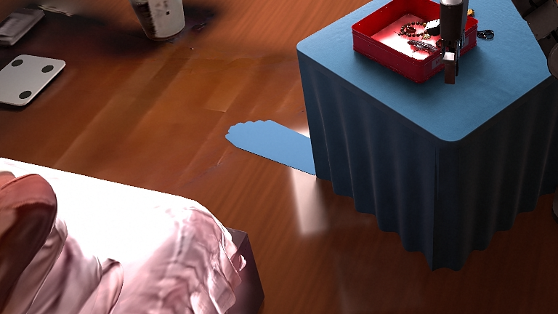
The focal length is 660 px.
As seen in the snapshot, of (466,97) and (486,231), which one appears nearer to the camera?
(466,97)

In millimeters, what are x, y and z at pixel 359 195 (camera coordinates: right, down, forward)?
(245, 117, 2011)

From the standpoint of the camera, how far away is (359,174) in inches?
76.49

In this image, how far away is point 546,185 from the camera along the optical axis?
1984 millimetres

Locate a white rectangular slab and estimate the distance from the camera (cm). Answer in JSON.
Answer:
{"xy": [14, 78], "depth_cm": 287.4}

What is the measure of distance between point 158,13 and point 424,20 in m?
1.38

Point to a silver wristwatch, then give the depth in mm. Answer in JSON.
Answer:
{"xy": [417, 45], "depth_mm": 1752}

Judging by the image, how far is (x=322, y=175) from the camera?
7.161ft

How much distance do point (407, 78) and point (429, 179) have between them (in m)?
0.26

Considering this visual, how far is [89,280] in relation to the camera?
1.30m

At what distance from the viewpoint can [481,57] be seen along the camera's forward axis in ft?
5.58

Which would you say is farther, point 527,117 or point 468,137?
point 527,117

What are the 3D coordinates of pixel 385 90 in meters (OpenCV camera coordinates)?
(0.268, -0.168, 1.660)

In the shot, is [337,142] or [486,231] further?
[337,142]

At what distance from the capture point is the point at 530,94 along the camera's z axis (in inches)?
62.53

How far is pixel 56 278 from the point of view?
1264 millimetres

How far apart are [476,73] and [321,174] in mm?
686

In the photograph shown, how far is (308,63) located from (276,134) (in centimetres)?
59.5

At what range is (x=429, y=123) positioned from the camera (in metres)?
1.55
